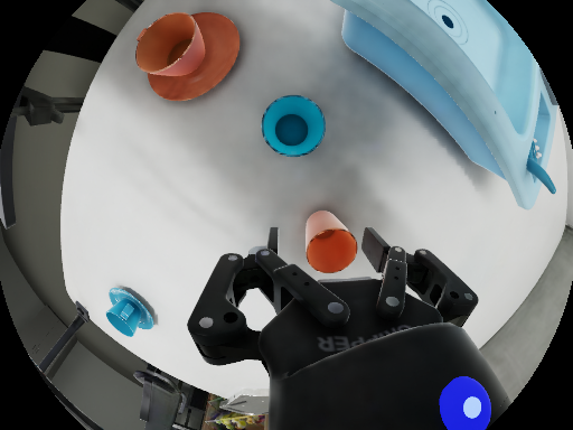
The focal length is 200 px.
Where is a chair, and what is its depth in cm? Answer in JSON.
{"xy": [161, 398], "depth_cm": 88.1}
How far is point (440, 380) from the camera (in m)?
0.022
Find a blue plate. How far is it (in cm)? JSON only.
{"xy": [144, 319], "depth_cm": 25.7}
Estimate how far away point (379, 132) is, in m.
0.167
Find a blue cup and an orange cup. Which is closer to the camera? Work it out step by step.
Blue cup: at (301, 124), depth ≈ 16.3 cm
Orange cup: at (320, 245), depth ≈ 19.1 cm
Compare the depths: 16.3 < 19.1
Closer: blue cup
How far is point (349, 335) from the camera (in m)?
0.064
